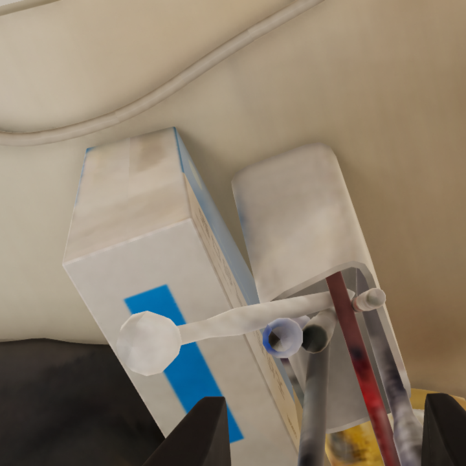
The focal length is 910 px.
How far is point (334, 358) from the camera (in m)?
0.434
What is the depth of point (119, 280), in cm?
34.8
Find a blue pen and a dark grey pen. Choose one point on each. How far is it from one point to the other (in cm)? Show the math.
Blue pen: at (285, 332), depth ~ 28.8 cm
Dark grey pen: at (316, 378), depth ~ 38.1 cm
Difference across the image ~ 3.1 cm
Depth difference = 38.1 - 28.8 = 9.3 cm
Distance = sqrt(difference across the image**2 + depth difference**2) = sqrt(3.1**2 + 9.3**2) = 9.8 cm
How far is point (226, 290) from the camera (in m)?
0.366
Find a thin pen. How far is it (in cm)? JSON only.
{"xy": [367, 299], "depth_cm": 32.3}
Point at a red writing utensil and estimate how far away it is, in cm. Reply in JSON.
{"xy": [358, 344], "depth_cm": 39.5}
